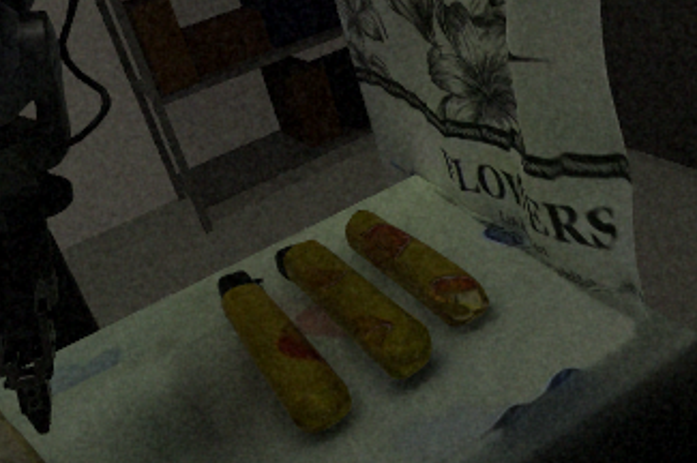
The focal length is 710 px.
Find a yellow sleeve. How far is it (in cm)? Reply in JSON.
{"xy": [318, 406], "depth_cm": 55.9}
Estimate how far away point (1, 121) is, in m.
0.451
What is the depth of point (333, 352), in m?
0.667
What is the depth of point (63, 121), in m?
0.475
